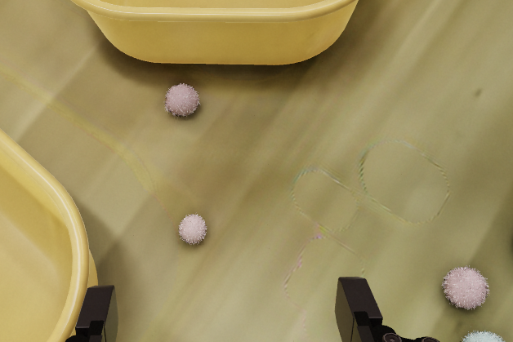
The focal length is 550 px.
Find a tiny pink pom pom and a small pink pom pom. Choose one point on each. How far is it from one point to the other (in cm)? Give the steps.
Tiny pink pom pom: at (189, 228), depth ≈ 26.0 cm
Small pink pom pom: at (176, 99), depth ≈ 28.4 cm
Offset across the image ≈ 6.4 cm
Depth offset = 28.4 - 26.0 = 2.4 cm
Distance = sqrt(offset across the image^2 + depth offset^2) = sqrt(6.4^2 + 2.4^2) = 6.8 cm
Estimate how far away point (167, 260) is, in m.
0.266
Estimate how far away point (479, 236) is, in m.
0.258
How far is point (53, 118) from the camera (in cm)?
30.2
